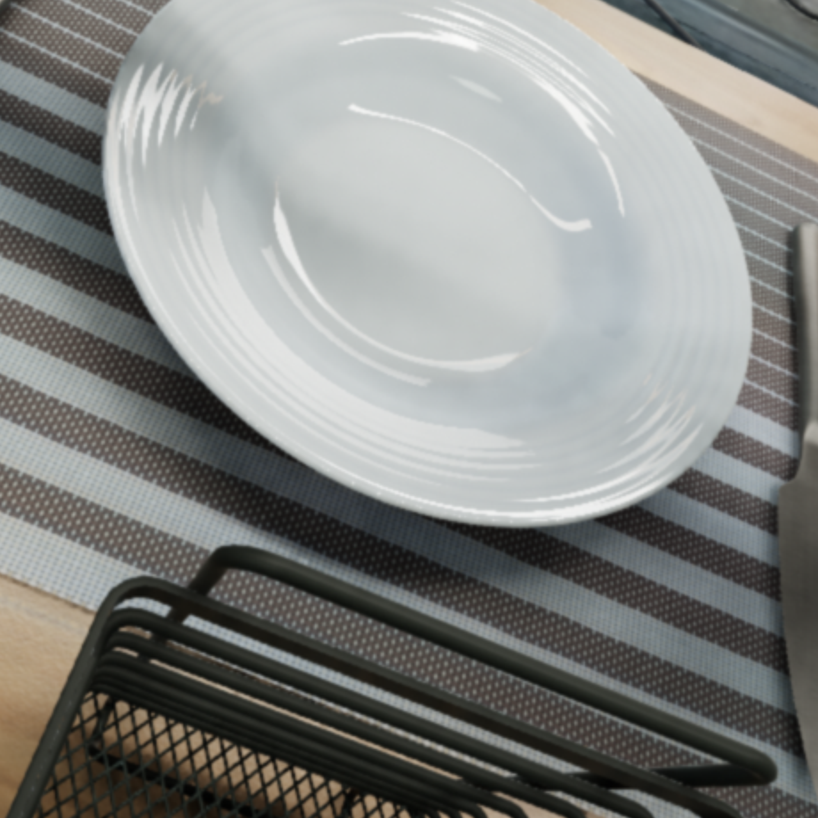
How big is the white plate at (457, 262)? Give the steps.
Real span ≈ 20.6 cm
Edge pixels: (135, 42), (719, 431)
Span in the image = √((719 − 135)² + (431 − 42)²) = 702 px
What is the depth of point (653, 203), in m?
0.292
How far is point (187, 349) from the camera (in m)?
0.207
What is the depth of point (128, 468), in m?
0.228
